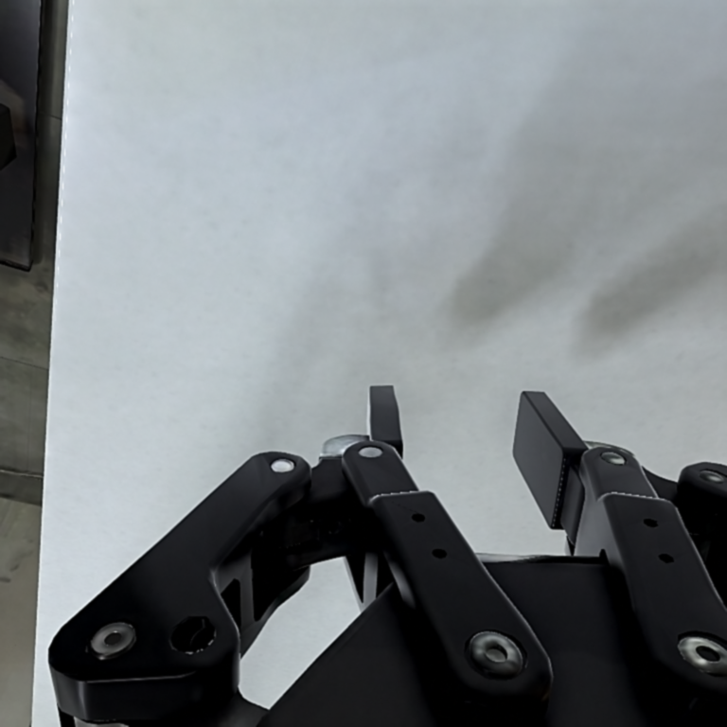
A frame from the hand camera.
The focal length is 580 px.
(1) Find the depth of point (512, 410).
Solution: I'd say 21.0 centimetres.
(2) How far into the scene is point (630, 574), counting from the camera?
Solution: Maybe 8.3 centimetres.
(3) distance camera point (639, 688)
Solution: Somewhere near 7.3 centimetres.
